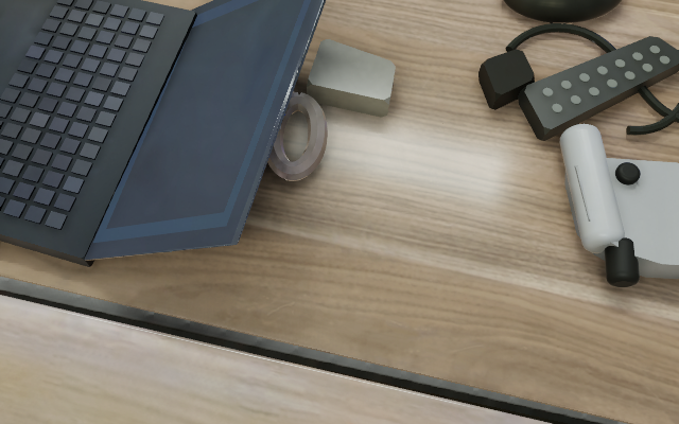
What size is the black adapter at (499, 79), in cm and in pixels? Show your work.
Real size: about 4.5 cm
Edge pixels: (481, 89), (530, 65)
Size in pixels = sqrt((530 - 481)^2 + (89 - 65)^2) = 55 px
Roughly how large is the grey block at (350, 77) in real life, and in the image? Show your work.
Real size: about 6.9 cm
Edge pixels: (311, 68), (392, 88)
Size in pixels = sqrt((392 - 311)^2 + (88 - 68)^2) = 83 px
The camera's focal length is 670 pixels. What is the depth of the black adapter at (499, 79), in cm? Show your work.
Depth = focal length * real size / size in pixels = 670 * 4.5 / 55 = 54.8 cm
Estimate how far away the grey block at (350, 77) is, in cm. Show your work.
Depth = focal length * real size / size in pixels = 670 * 6.9 / 83 = 55.7 cm
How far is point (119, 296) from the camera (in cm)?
49.5
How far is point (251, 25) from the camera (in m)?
0.53
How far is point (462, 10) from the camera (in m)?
0.63
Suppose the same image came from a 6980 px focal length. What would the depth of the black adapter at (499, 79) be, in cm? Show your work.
Depth = focal length * real size / size in pixels = 6980 * 4.5 / 55 = 571.1 cm
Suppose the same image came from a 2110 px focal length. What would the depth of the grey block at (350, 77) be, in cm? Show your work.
Depth = focal length * real size / size in pixels = 2110 * 6.9 / 83 = 175.4 cm
